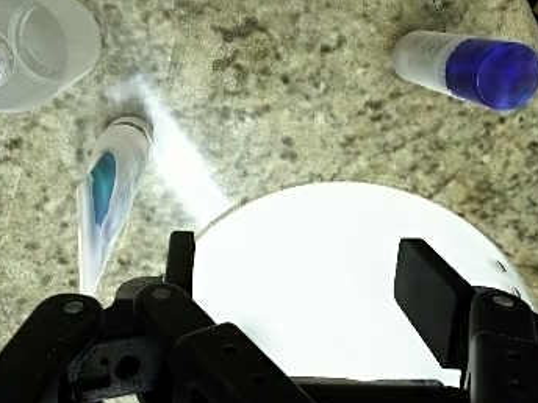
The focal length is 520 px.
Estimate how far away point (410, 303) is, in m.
0.152
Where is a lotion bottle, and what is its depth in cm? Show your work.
Position in the image: (429, 49)
Opposite edges: (425, 86), (444, 33)
Size in pixels = √((444 − 425)² + (86 − 33)²) = 56 px
Real size ≈ 3.5 cm
Depth = focal length × real size / size in pixels = 520 × 3.5 / 56 = 32.5 cm
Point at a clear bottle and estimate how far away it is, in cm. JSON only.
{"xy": [43, 41], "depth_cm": 24.9}
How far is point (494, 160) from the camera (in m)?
0.408
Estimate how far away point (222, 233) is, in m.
0.556
